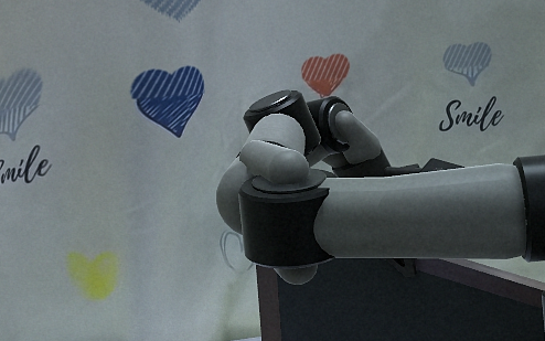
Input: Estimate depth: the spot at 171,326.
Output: 2.33 m
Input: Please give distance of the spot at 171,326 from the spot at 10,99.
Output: 0.38 m
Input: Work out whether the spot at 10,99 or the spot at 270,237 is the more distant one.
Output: The spot at 10,99
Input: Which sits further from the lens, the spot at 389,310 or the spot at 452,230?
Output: The spot at 389,310
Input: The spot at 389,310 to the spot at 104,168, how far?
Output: 0.44 m
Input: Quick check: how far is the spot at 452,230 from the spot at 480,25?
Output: 0.85 m
